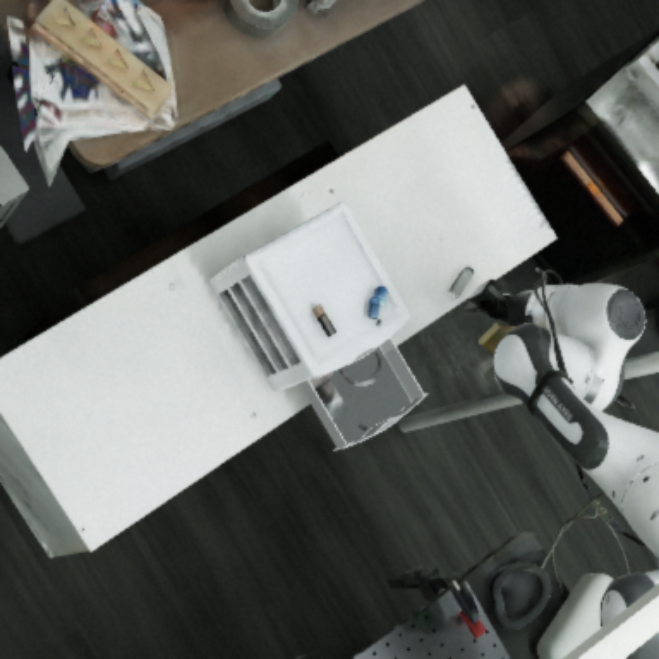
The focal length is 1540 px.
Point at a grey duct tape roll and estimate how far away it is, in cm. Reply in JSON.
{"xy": [270, 21], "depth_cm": 242.7}
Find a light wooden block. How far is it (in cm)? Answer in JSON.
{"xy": [76, 42], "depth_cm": 229.3}
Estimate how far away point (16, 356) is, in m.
2.15
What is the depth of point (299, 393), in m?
2.32
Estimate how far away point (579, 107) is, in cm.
303.2
